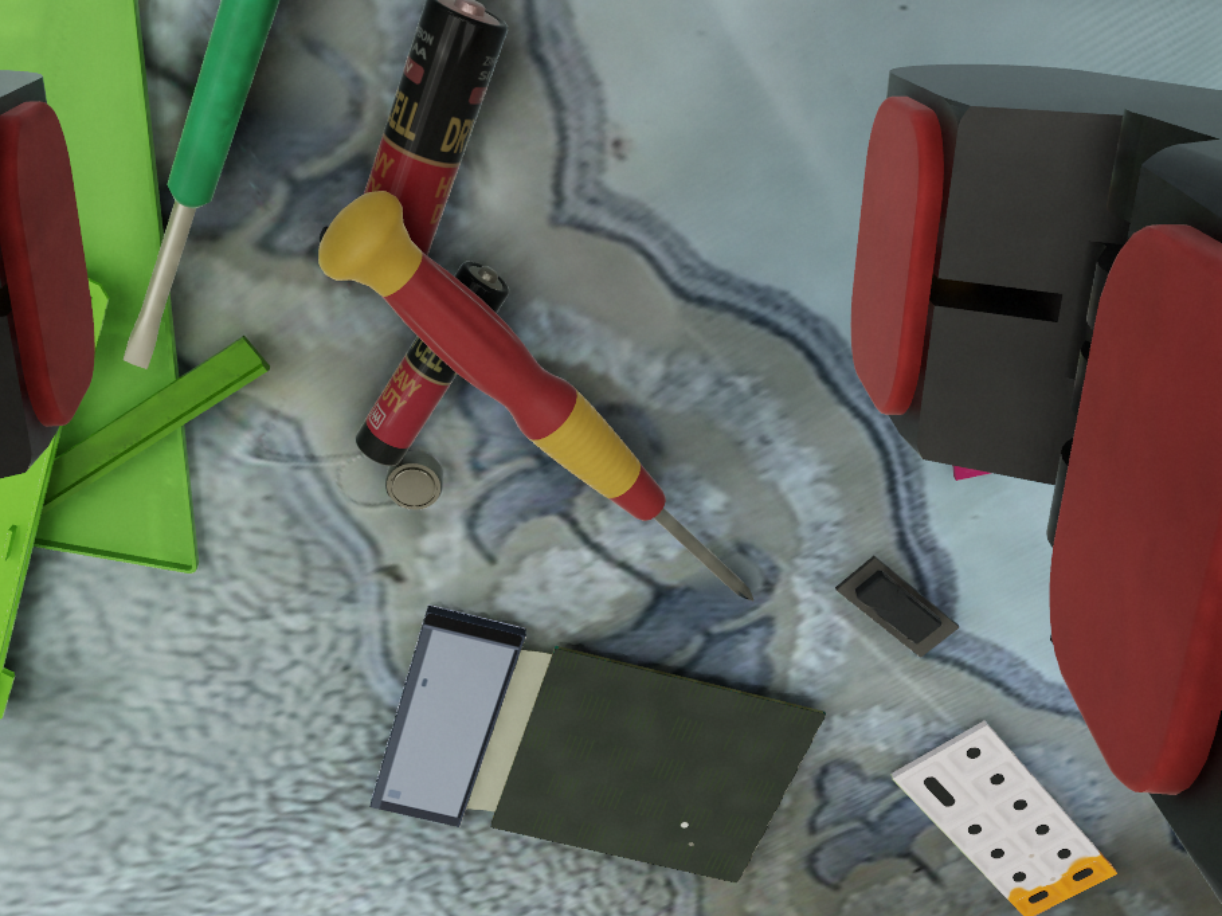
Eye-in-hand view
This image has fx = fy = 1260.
How long would the dark green circuit board near (731,752) be if I held it up to a ruler? [millimetres] Use a full sentence.
The longest visible dimension of the dark green circuit board near (731,752) is 94 mm.
Say how far the dark green circuit board near (731,752) is from the black red battery near (418,388). [millimetres] Use a full sentence.
A straight line from the dark green circuit board near (731,752) to the black red battery near (418,388) would be 118 mm long.
At what distance from the camera does the black red battery near (418,388) appear? [millimetres] Use a full sentence.
In camera coordinates, the black red battery near (418,388) has a depth of 237 mm.
